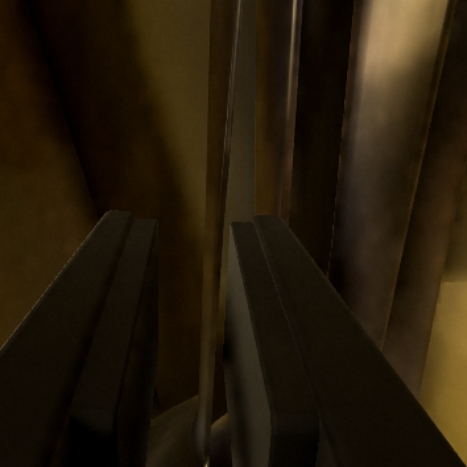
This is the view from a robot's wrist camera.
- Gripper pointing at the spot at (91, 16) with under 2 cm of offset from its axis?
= No
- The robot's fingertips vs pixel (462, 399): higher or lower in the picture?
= Higher
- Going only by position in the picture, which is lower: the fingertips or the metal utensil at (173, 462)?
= The metal utensil at (173, 462)
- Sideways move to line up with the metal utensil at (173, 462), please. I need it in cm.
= 0.4 to the left
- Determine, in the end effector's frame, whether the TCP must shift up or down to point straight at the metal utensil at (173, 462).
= down
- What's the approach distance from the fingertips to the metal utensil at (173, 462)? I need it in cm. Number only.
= 0.7
